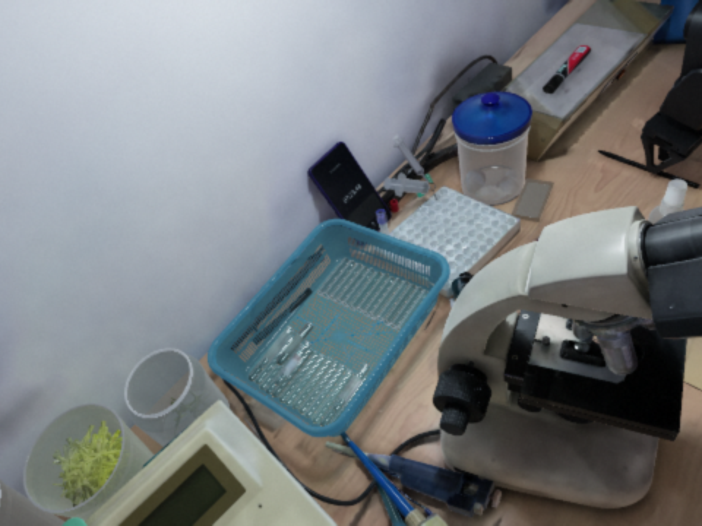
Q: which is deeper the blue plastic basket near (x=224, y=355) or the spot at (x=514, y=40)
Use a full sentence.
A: Between the blue plastic basket near (x=224, y=355) and the spot at (x=514, y=40), the greater distance from the camera belongs to the spot at (x=514, y=40).
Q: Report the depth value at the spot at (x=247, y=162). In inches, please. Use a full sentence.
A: Seen from the camera, the spot at (x=247, y=162) lies at a depth of 30.2 in.
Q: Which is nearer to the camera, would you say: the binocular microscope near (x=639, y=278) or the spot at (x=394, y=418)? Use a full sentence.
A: The binocular microscope near (x=639, y=278) and the spot at (x=394, y=418) differ in depth, and the closer of them is the binocular microscope near (x=639, y=278).
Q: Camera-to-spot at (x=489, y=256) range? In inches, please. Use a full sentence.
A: From the viewpoint of this photo, the spot at (x=489, y=256) is 33.3 in away.
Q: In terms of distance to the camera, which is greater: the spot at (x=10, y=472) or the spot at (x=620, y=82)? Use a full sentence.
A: When the spot at (x=10, y=472) and the spot at (x=620, y=82) are compared by camera distance, the farther is the spot at (x=620, y=82).
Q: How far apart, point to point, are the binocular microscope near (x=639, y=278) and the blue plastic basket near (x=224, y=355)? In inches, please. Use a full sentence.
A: Taking depth into account, the binocular microscope near (x=639, y=278) and the blue plastic basket near (x=224, y=355) are 21.3 in apart.
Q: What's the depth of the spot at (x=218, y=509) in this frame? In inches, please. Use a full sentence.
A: The estimated depth of the spot at (x=218, y=509) from the camera is 22.0 in.
